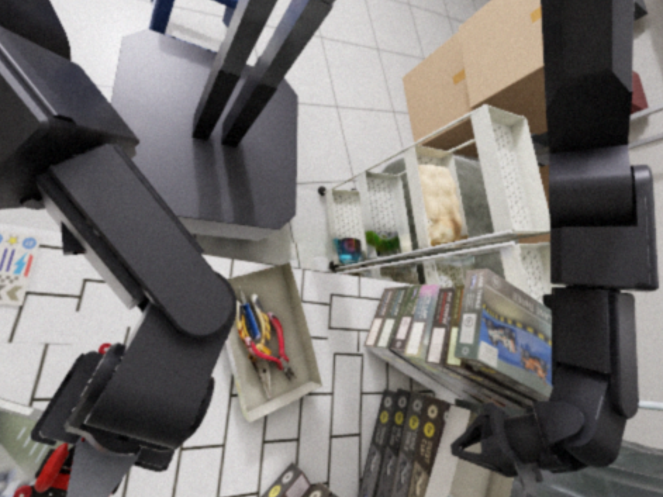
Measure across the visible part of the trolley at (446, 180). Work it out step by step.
Real size ≈ 76.6 cm
Endpoints: (326, 202), (537, 165)
Size in pixels = √((537 - 326)² + (202 - 165)²) = 214 px
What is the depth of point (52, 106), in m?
0.197
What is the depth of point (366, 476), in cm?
64.2
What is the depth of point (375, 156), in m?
1.797
